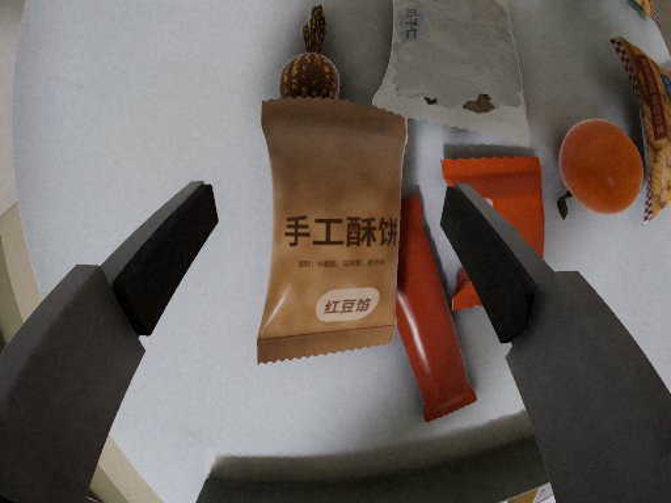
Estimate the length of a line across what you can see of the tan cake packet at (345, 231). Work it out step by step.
True size ≈ 3.7 cm
Edge pixels: (271, 230), (399, 232)
Apparent size = √((399 - 271)² + (232 - 230)²) = 128 px
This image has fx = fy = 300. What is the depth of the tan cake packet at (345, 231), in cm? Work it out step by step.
Distance from the camera = focal length · true size / apparent size = 300 · 3.7 / 128 = 8.7 cm
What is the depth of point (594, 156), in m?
0.089
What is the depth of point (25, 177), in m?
0.124
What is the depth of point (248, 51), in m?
0.117
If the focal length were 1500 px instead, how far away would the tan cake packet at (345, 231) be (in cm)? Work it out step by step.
Distance from the camera = focal length · true size / apparent size = 1500 · 3.7 / 128 = 43.4 cm
